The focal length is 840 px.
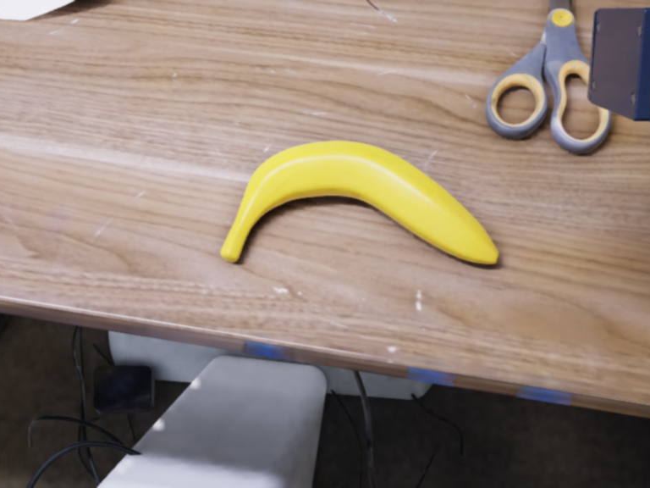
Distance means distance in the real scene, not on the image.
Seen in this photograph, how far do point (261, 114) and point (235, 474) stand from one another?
18.83 inches

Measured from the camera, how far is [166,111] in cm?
58.4

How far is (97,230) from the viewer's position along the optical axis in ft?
1.772

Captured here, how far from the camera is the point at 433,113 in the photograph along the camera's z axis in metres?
0.580

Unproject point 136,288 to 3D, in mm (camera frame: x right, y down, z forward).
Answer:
(-117, 28, 521)

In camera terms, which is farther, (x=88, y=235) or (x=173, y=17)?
(x=173, y=17)

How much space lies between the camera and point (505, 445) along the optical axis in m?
1.340

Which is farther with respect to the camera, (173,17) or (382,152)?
(173,17)

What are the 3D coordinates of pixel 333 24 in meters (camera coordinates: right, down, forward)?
(0.006, -0.162, 0.619)

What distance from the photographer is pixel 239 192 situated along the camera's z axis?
0.552m

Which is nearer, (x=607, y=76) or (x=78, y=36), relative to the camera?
(x=607, y=76)

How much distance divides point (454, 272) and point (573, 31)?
208 millimetres

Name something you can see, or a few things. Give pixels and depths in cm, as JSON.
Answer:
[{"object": "yellow toy banana", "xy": [404, 195], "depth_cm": 51.3}]

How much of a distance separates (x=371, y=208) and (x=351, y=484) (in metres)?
0.868

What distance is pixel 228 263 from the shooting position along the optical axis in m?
0.528

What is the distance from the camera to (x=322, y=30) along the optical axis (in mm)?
616

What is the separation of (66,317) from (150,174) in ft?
0.354

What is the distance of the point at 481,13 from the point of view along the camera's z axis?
622 millimetres
